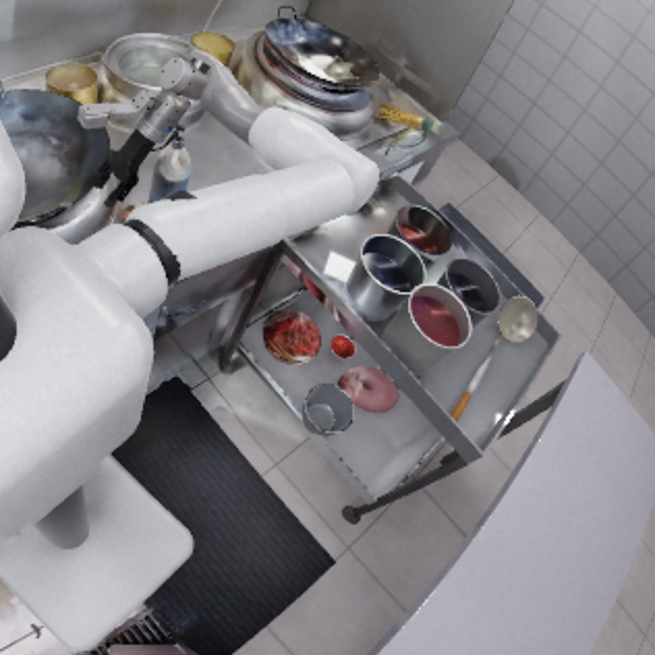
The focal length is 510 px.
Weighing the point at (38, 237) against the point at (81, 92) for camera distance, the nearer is the point at (38, 237).
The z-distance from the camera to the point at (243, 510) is 162.3 cm.
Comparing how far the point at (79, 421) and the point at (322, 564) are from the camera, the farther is the point at (322, 564).
